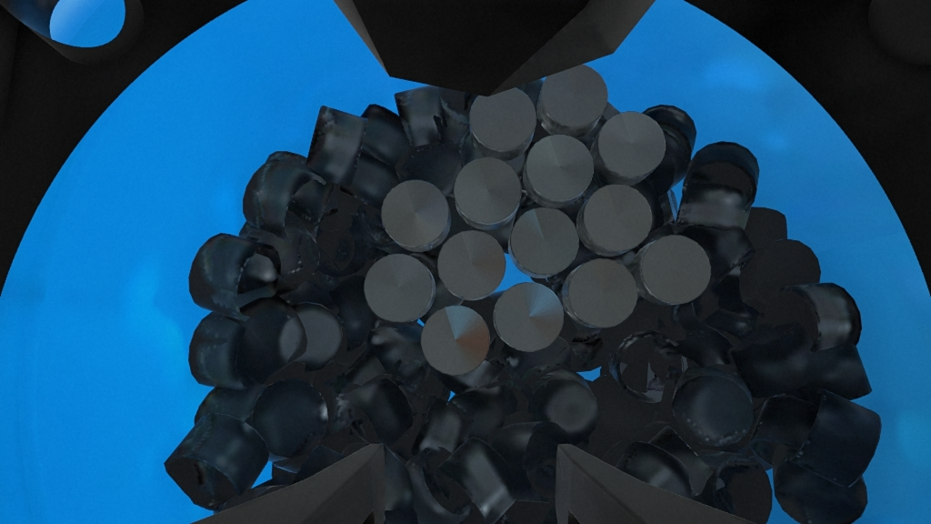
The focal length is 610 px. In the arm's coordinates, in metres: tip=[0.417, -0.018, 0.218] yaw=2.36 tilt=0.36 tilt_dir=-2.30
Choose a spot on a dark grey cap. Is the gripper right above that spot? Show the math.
Dark grey cap: pixel (546, 249)
Spot straight below the gripper: (474, 397)
Error right in the picture ≈ 0.029 m
Error up in the picture ≈ 0.060 m
Picture right, in the arm's axes = (cos(yaw), sin(yaw)) = (cos(2.36), sin(2.36)) = (-0.710, 0.704)
Picture up, in the arm's axes = (-sin(yaw), cos(yaw)) = (-0.704, -0.710)
Move = error right * picture right + error up * picture up = 0.029 * (-0.710, 0.704) + 0.060 * (-0.704, -0.710) = (-0.063, -0.022) m
New position = tip + move = (0.417, -0.018) + (-0.063, -0.022) = (0.354, -0.040) m
Distance to move = sqrt((-0.063)^2 + (-0.022)^2) = 0.067 m
Lined up (within 0.02 m)? 0.067 >= 0.02, so no
